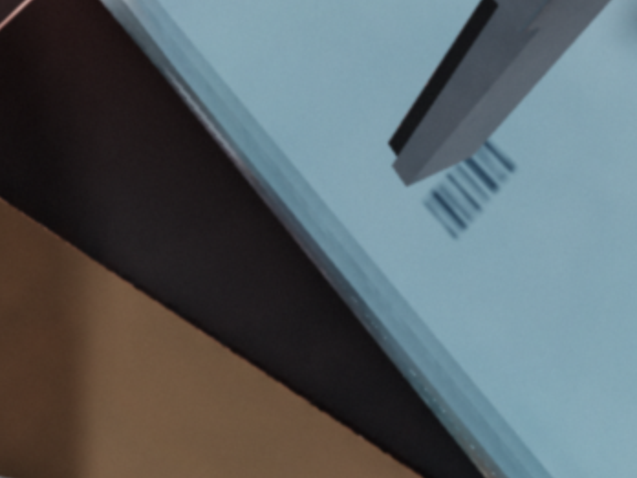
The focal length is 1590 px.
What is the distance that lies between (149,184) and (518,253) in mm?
117

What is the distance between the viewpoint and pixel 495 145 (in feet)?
1.269

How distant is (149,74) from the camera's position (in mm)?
453

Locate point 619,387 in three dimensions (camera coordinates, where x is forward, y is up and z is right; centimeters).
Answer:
(36.1, -3.4, 6.8)

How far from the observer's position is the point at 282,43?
41.8 centimetres

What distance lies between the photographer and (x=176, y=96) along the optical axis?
0.448 m

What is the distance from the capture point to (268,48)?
41.9 cm

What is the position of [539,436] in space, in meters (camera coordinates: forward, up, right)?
(0.366, -0.045, 0.051)

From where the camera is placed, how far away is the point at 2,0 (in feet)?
3.278

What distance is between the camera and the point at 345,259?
40.6 centimetres

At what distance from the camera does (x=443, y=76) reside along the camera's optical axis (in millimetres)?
219

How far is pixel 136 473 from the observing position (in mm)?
419

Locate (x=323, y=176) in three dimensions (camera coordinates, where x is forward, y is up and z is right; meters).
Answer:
(0.404, 0.016, 0.001)

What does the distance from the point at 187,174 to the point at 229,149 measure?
16 mm
